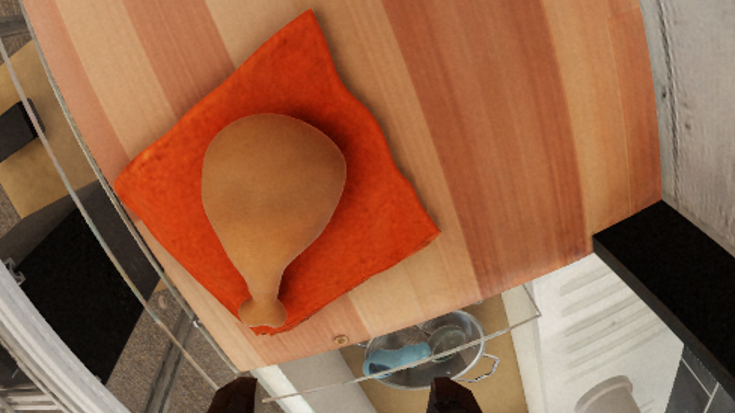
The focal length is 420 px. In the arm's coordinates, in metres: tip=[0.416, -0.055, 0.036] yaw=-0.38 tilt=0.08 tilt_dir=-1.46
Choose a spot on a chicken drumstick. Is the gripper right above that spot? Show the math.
Chicken drumstick: at (265, 178)
Spot straight below the gripper: (342, 277)
Offset right in the picture ~ -0.023 m
Offset up in the picture ~ 0.062 m
Picture right, in the arm's axes = (cos(yaw), sin(yaw)) = (cos(-0.38), sin(-0.38)) = (0.929, -0.371)
Picture up, in the arm's axes = (-sin(yaw), cos(yaw)) = (0.371, 0.929)
Move = offset right * picture right + offset up * picture up = -0.023 * (0.929, -0.371) + 0.062 * (0.371, 0.929) = (0.002, 0.066) m
Goal = tip + move = (0.416, -0.055) + (0.002, 0.066) = (0.418, 0.011) m
Distance to move = sqrt(0.002**2 + 0.066**2) = 0.066 m
Lined up (within 0.02 m)? 0.066 >= 0.02, so no
